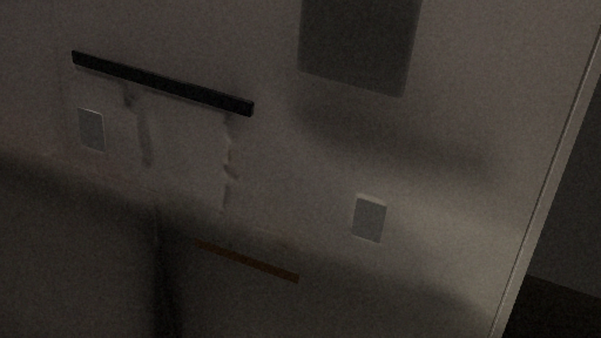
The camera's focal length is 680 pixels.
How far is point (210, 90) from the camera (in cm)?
162.0
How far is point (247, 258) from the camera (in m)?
1.870
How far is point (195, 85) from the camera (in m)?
1.637
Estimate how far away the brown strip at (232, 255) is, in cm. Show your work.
True span ≈ 31.8 cm
Edges: (195, 242), (298, 279)
Span in the image = √((298 - 195)² + (279 - 242)²) = 109 px
Depth = focal length × true span / span in the image = 680 × 31.8 / 109 = 198.4 cm
